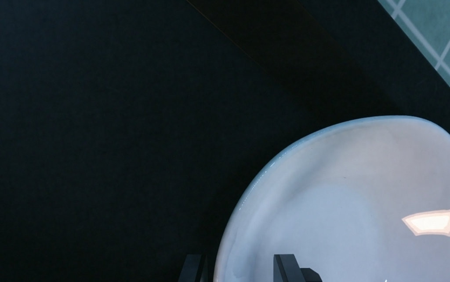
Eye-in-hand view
Lining my fingers up with point x=157, y=201 takes a sideways move of 3.0 cm to the left.
Relative to the jaws, the side-to-side position of point x=316, y=44 is 2.7 cm to the right.
The z-distance from the camera to point x=316, y=44 is 15.6 cm.
The distance separating point x=337, y=32 from the fingertips is 9.5 cm.
